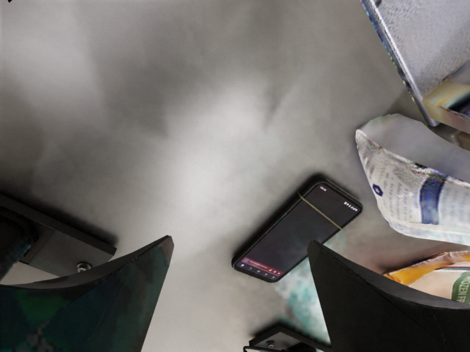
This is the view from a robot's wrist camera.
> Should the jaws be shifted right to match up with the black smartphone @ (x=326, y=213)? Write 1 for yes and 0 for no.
1
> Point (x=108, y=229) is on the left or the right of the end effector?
Left.
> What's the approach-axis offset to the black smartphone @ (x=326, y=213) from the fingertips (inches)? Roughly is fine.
4 in.
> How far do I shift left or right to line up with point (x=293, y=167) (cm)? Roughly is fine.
Right by 5 cm.
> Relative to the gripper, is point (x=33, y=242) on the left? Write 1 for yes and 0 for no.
1
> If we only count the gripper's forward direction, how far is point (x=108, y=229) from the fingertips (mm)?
69 mm.
